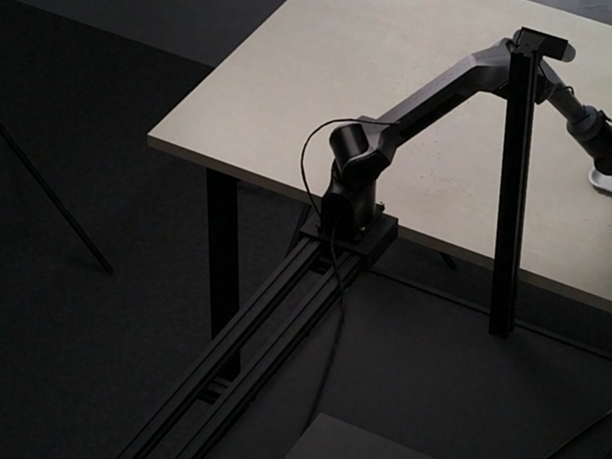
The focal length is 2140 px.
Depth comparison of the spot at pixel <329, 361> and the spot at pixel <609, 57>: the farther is the spot at pixel <609, 57>.
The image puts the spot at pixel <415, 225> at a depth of 343 cm.
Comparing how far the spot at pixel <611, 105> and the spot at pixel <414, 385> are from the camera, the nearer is the spot at pixel <414, 385>.
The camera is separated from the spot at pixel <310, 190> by 350 cm.
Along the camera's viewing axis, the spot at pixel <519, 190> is 307 cm out.
